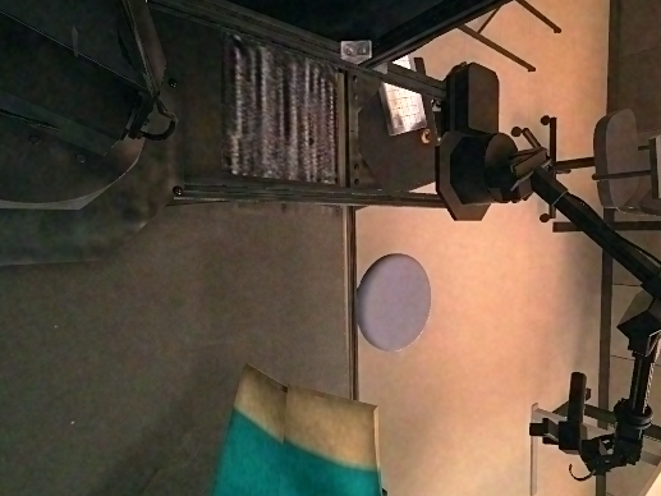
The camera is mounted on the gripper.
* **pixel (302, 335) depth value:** 46.4 centimeters
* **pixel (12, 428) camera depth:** 32.2 centimeters
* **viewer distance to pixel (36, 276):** 32.8 centimeters
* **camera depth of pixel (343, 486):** 14.5 centimeters
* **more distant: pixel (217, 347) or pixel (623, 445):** Pixel (623, 445)
